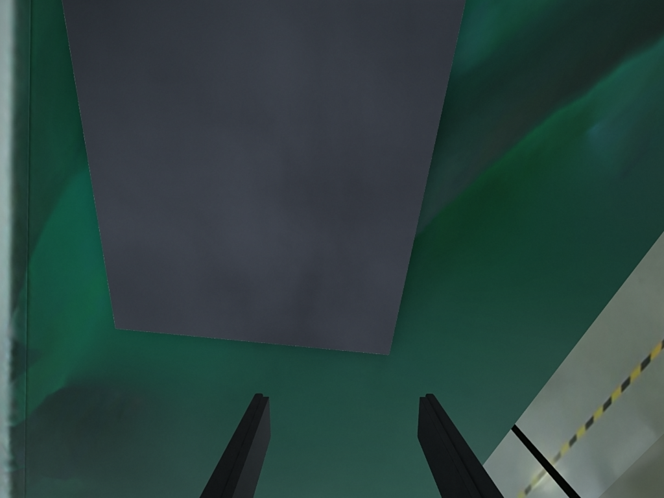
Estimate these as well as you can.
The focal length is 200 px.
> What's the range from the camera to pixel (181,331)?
~0.136 metres
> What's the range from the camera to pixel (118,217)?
~0.117 metres
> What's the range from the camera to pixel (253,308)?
~0.132 metres
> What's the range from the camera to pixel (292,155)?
~0.110 metres
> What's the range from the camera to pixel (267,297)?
~0.130 metres
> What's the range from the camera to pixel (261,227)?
~0.119 metres
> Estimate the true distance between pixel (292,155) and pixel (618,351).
~1.880 metres
